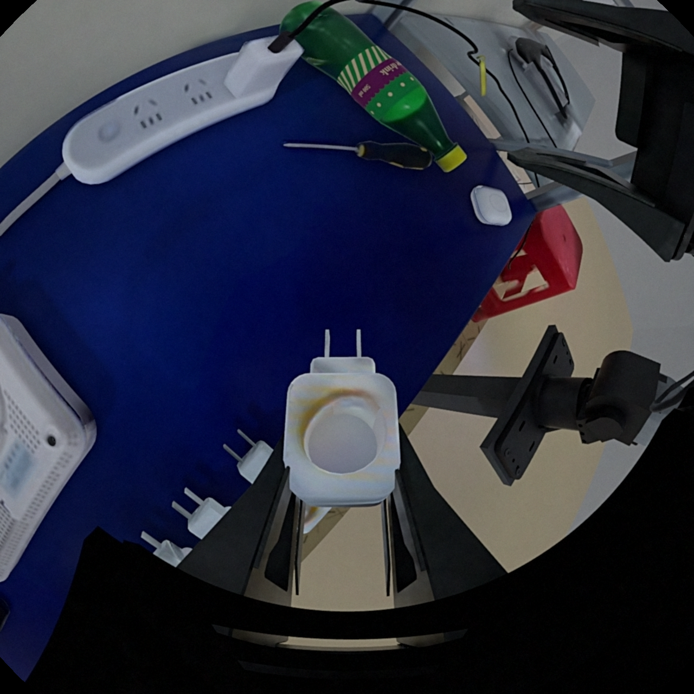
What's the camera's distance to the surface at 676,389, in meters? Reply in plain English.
The surface at 676,389 is at a depth of 0.190 meters.
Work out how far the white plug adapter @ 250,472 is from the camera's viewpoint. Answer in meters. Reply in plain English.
The camera is separated from the white plug adapter @ 250,472 by 0.188 meters.
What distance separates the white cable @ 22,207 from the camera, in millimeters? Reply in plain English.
The depth of the white cable @ 22,207 is 128 millimeters.
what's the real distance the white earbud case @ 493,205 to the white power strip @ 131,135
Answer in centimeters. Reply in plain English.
A straight line from the white earbud case @ 493,205 to the white power strip @ 131,135 would be 35.6 centimeters long.
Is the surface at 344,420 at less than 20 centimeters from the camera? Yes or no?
Yes
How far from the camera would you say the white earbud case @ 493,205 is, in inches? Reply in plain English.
The z-distance from the camera to the white earbud case @ 493,205 is 12.4 inches.
